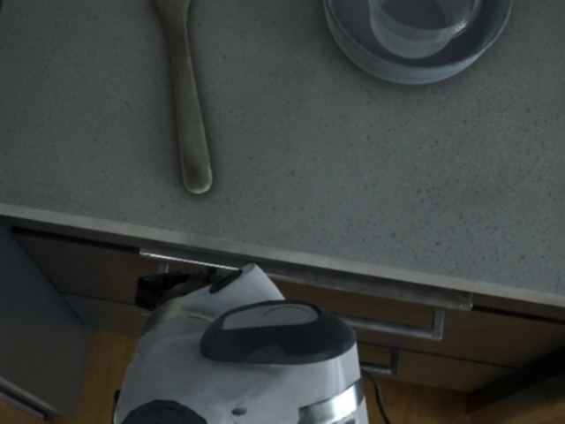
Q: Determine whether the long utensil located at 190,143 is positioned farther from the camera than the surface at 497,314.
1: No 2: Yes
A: 1: No
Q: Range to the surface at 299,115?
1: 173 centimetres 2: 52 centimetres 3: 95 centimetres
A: 3: 95 centimetres
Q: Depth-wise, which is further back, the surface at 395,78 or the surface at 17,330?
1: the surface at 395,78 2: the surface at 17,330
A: 2: the surface at 17,330
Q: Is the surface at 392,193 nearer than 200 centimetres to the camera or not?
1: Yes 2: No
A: 1: Yes
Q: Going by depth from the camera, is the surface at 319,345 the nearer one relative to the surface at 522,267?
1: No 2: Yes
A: 2: Yes
